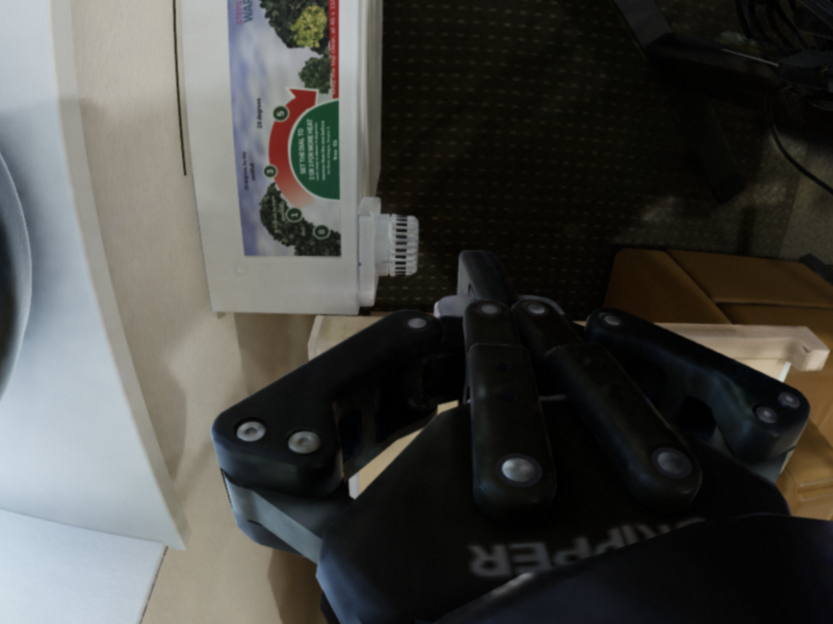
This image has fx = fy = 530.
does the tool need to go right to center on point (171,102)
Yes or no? No.
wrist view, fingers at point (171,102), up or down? Up.
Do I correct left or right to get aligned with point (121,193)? Left.
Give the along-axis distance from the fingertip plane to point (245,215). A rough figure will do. 21 centimetres.
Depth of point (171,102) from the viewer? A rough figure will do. 31 centimetres.
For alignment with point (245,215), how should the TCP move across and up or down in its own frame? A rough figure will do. 13 centimetres left / 5 centimetres down.
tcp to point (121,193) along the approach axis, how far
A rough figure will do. 11 centimetres.
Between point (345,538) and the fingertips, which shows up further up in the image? The fingertips.
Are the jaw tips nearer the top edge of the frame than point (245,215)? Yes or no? No.
